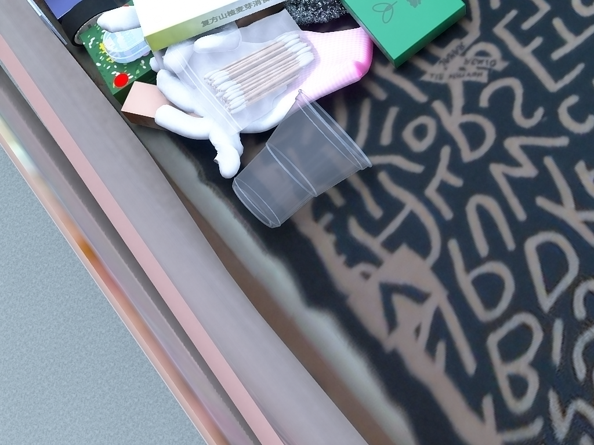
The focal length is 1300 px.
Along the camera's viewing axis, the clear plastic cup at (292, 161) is 78.4 cm out.
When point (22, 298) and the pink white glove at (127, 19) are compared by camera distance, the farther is point (22, 298).
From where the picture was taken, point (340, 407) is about 76.1 cm away.
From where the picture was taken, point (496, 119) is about 80.7 cm away.
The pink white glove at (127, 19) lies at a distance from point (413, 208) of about 23.7 cm.
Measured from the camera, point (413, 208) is 80.0 cm away.
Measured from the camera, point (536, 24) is 82.7 cm away.
